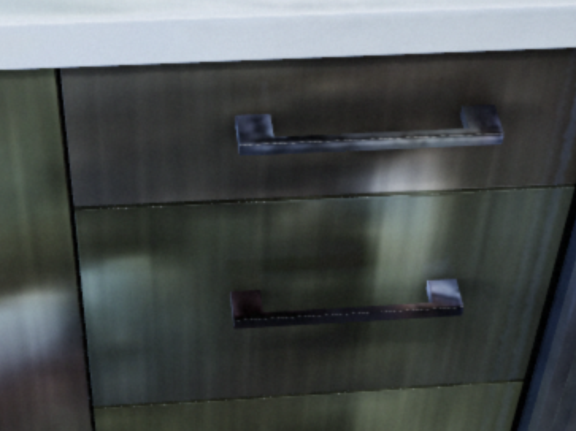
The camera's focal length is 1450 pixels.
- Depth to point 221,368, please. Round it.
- 1.4 metres
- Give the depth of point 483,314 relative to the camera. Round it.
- 1.3 metres
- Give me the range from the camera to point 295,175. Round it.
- 1.2 metres
